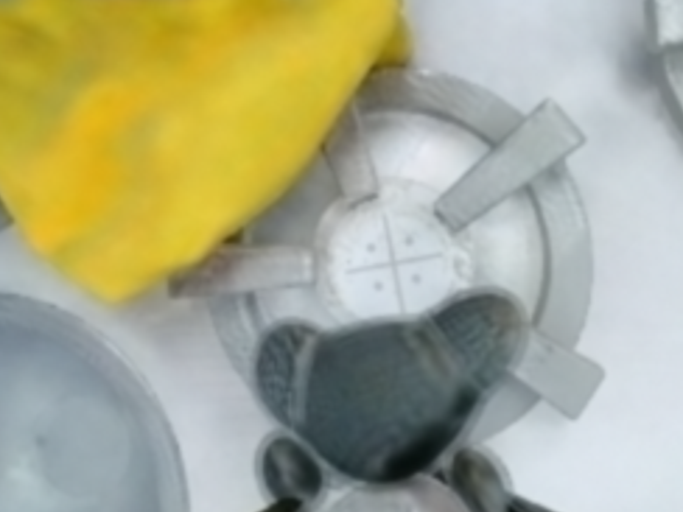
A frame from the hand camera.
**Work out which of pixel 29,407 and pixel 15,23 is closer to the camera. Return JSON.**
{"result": "pixel 15,23"}

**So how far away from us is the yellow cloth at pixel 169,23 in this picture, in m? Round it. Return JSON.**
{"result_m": 0.17}

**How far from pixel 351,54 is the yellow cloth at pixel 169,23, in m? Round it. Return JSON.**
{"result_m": 0.06}

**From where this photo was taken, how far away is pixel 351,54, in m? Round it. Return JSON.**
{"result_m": 0.15}

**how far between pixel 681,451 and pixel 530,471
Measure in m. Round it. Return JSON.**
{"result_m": 0.05}

